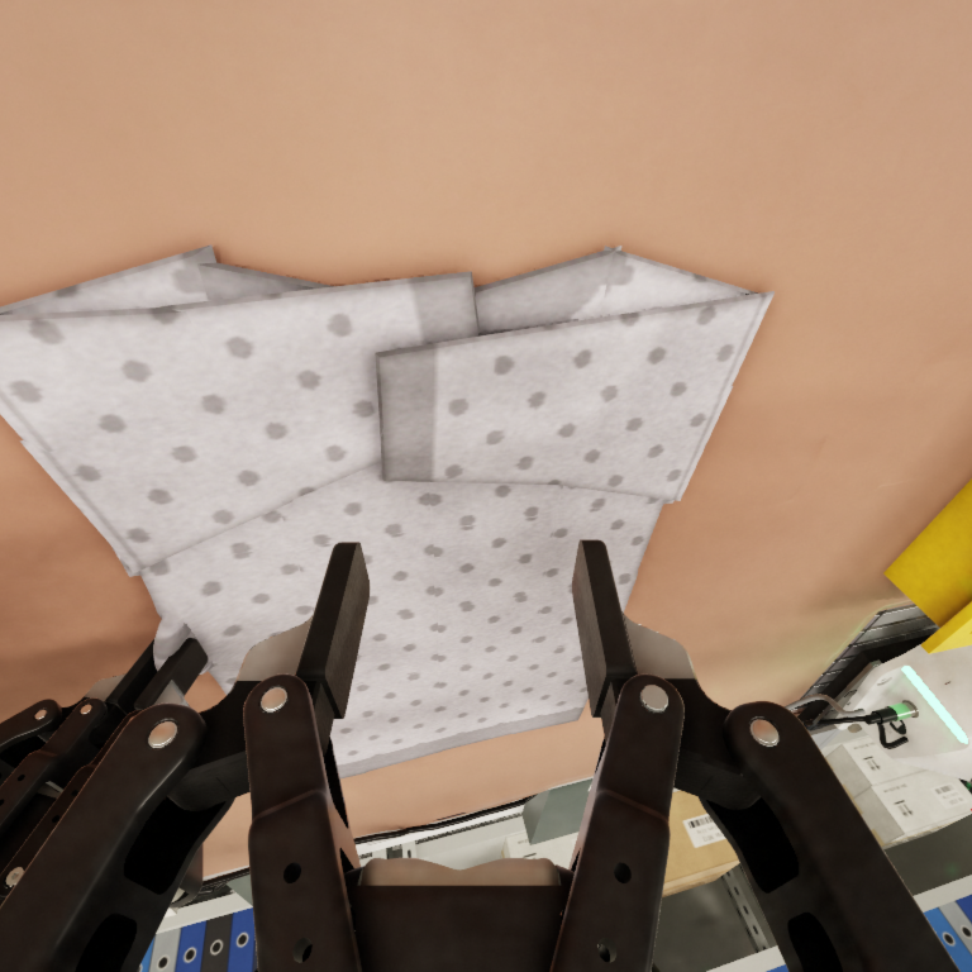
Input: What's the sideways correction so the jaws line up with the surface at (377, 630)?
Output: Left: 6.3 centimetres.
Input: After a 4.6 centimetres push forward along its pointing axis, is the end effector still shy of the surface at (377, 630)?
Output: Yes.
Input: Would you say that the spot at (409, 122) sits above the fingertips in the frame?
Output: Yes.
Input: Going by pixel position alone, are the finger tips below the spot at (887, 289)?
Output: Yes.
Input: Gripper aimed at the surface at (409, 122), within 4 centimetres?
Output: No.
